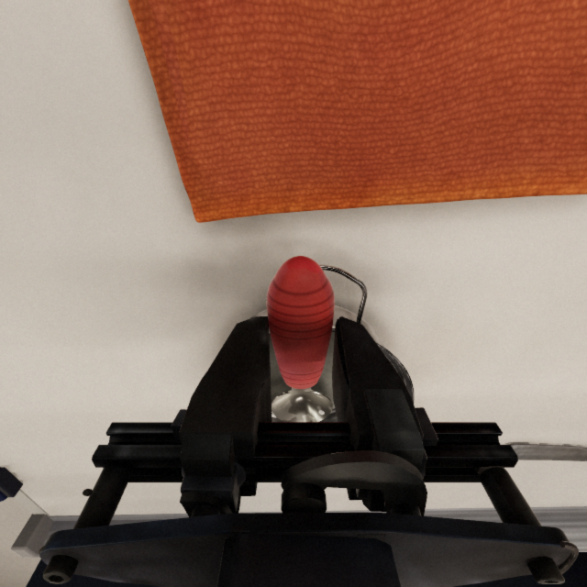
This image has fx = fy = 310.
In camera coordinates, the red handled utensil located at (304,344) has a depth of 11.2 centimeters.
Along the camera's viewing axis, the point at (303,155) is 10.9 centimeters out.
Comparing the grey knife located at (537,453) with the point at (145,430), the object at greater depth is the grey knife located at (537,453).
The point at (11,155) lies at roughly 11.8 centimeters from the camera.
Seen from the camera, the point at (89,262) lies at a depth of 14.3 centimeters.
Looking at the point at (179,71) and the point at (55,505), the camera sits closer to the point at (179,71).
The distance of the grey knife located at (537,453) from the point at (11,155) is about 33.6 centimeters.
